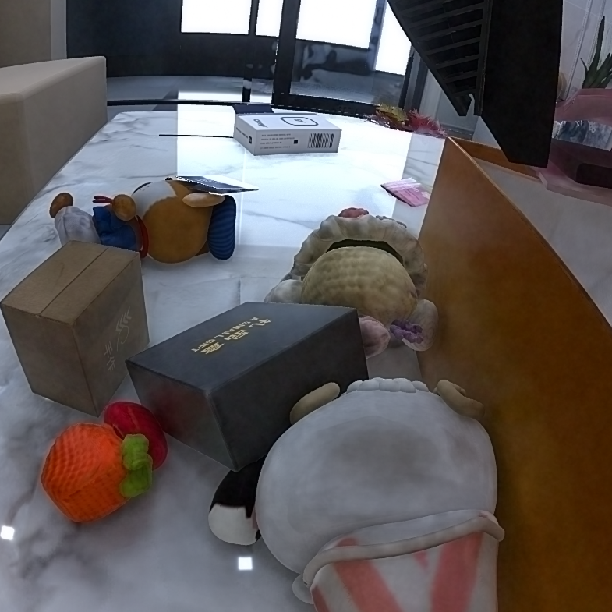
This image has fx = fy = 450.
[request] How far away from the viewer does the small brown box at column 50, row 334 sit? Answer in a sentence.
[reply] The small brown box at column 50, row 334 has a depth from the camera of 16.0 centimetres.
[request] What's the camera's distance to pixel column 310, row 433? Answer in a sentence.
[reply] The camera is separated from pixel column 310, row 433 by 13.1 centimetres.
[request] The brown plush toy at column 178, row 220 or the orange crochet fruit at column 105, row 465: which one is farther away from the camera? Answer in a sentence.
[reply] Depth comparison of the brown plush toy at column 178, row 220 and the orange crochet fruit at column 105, row 465: the farther is the brown plush toy.
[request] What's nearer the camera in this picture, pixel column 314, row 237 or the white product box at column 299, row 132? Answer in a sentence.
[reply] Weighing pixel column 314, row 237 against the white product box at column 299, row 132 for camera distance, the nearer is pixel column 314, row 237.
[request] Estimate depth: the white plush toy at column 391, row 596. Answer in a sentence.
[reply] The white plush toy at column 391, row 596 is at a depth of 9.5 centimetres.
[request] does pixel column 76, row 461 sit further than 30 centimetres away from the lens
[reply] no
